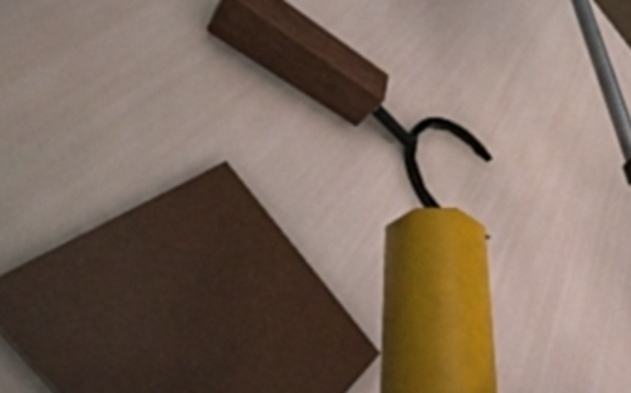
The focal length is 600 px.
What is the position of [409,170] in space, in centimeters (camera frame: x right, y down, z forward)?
(5.1, -1.3, 31.4)

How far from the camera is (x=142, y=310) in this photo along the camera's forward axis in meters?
0.202

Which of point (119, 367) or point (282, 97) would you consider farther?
point (282, 97)

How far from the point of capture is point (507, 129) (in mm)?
394

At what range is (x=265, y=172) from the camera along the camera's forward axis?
10.47 inches

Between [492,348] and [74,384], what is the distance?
0.420ft

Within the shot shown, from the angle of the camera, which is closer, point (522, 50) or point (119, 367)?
point (119, 367)

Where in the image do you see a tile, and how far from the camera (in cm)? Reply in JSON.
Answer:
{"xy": [172, 358], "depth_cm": 19.9}

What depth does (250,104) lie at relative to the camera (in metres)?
0.280

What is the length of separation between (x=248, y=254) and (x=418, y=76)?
183mm

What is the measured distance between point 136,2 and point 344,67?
0.291ft

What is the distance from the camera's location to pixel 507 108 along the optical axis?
40.7cm

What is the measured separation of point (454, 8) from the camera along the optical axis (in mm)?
428

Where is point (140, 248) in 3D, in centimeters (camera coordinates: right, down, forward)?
(-5.7, 1.8, 21.3)

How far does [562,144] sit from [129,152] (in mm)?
316

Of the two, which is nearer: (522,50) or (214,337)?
(214,337)

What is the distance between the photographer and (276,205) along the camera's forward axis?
26.1cm

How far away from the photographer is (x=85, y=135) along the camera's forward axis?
0.760 feet
